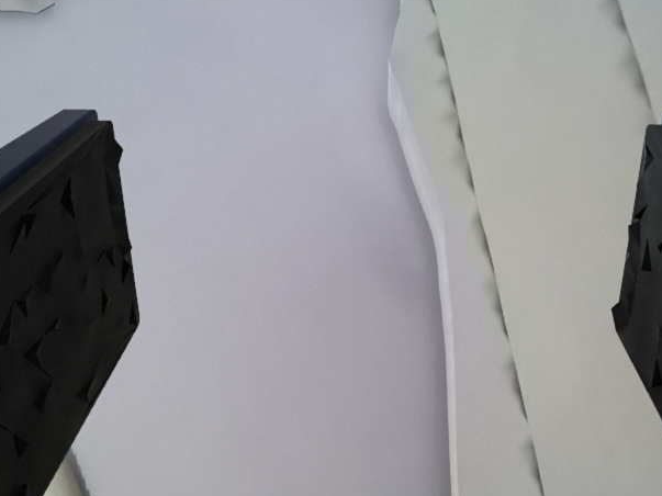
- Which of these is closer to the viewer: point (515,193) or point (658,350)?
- point (658,350)
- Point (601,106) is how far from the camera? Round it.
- about 10 inches
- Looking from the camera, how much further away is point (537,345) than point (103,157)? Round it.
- about 7 inches
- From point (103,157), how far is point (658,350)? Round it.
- about 2 inches
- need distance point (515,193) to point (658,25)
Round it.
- about 3 inches
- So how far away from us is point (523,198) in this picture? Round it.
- about 11 inches
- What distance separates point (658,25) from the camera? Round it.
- about 9 inches
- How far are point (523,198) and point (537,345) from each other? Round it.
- about 2 inches
